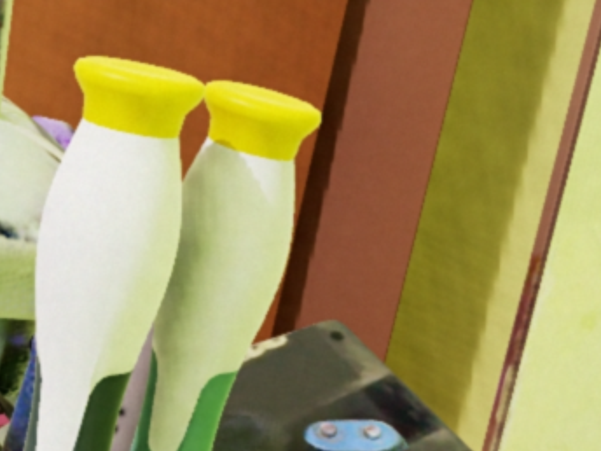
<question>The point at (575, 63) further away than the green white screwdriver near (191, 324)? Yes or no?</question>
<answer>yes</answer>
<question>The point at (100, 35) further away than the point at (479, 53)? Yes or no?</question>
<answer>no</answer>
<question>The point at (400, 441) further away than the point at (476, 383)? Yes or no?</question>
<answer>no</answer>
<question>The point at (285, 13) further away than the point at (322, 425)? Yes or no?</question>
<answer>yes</answer>
